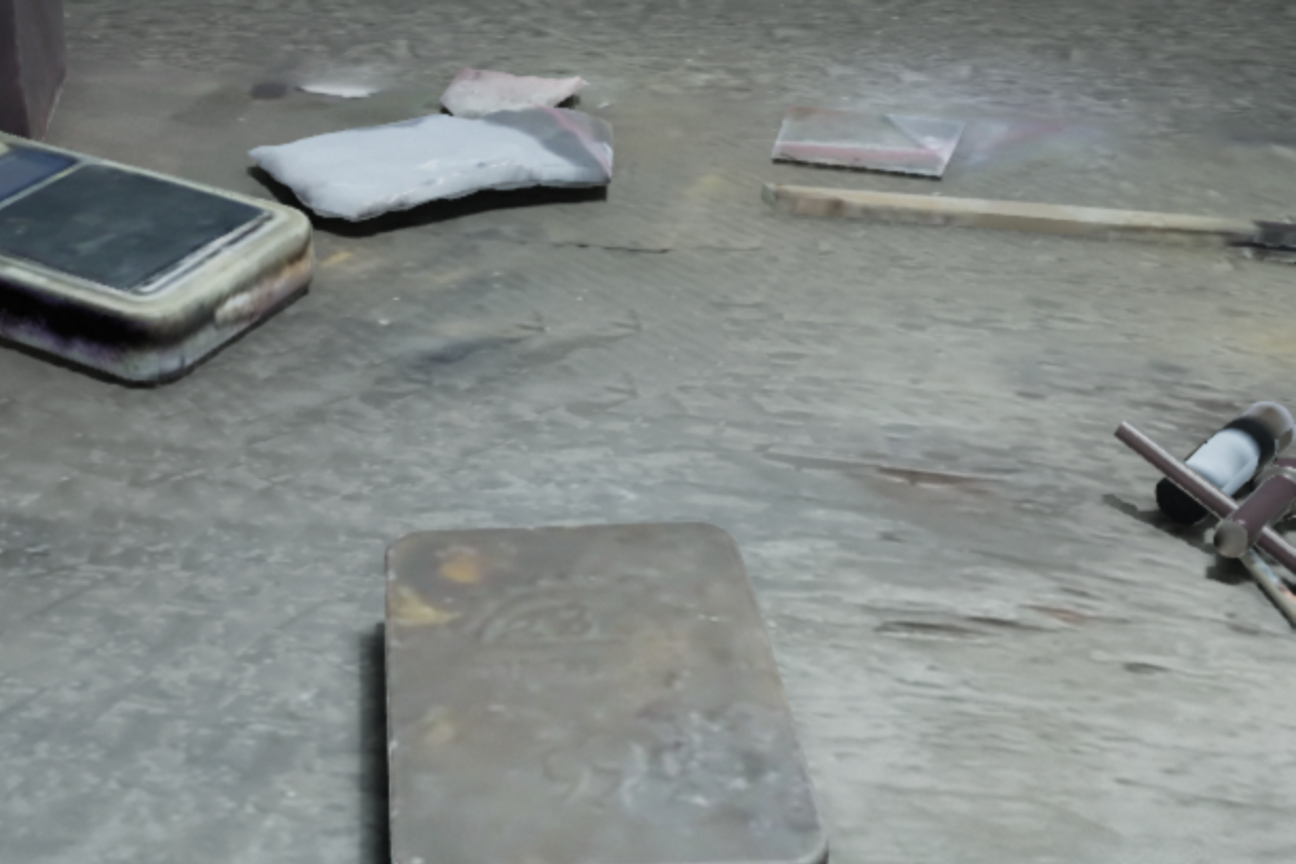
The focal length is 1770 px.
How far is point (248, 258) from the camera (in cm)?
40.5
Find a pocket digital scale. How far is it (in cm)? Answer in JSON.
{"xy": [125, 286], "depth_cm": 39.1}
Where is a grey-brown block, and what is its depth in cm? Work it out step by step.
Pixel: (540, 810)
Opposite edges: (387, 755), (800, 742)
Size in pixels = √((800 − 387)² + (755 − 742)²) = 413 px
Real size ≈ 6.2 cm
Depth = focal length × real size / size in pixels = 1770 × 6.2 / 413 = 26.6 cm
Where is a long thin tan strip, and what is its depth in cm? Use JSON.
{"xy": [1227, 235], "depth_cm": 45.7}
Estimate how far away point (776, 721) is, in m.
0.269
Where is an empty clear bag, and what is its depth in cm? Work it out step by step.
Pixel: (882, 142)
Opposite edges: (780, 131), (953, 148)
Size in pixels = √((953 − 780)² + (148 − 131)²) = 174 px
Real size ≈ 4.9 cm
Depth = focal length × real size / size in pixels = 1770 × 4.9 / 174 = 49.8 cm
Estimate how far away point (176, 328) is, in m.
0.387
